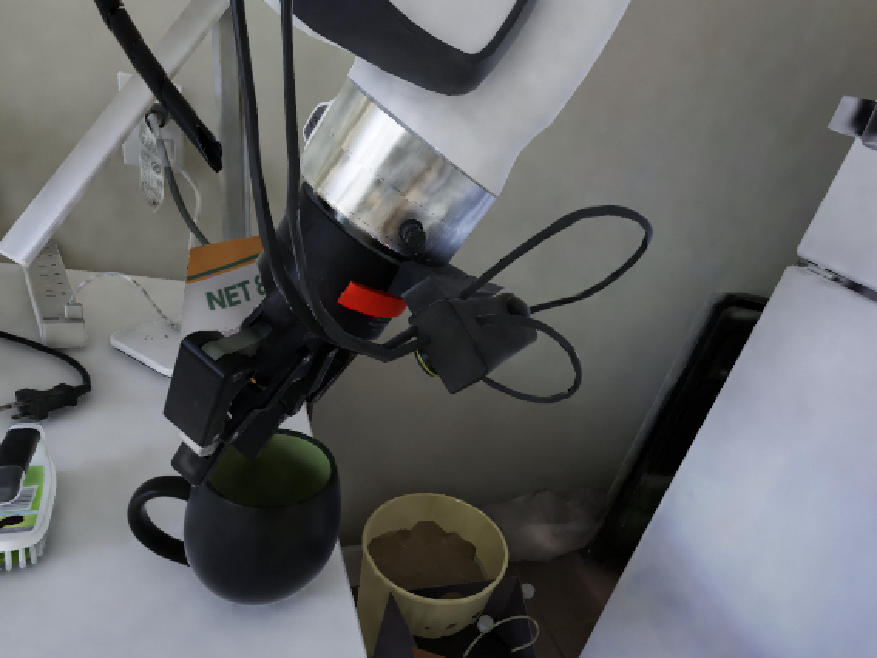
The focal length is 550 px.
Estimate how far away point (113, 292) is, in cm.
74.1
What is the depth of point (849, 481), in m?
0.680
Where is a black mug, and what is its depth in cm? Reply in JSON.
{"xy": [253, 521], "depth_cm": 35.3}
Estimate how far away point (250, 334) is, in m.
0.268
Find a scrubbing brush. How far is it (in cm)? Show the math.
Position in the image: (14, 470)
Edge pixels: (4, 562), (31, 423)
Apparent span = √((31 - 4)² + (562 - 423)²) = 142 px
Actual span ≈ 10.1 cm
Depth = focal length × actual span / apparent span = 550 × 10.1 / 142 = 39.1 cm
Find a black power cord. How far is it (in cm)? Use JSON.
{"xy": [33, 408], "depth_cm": 50.1}
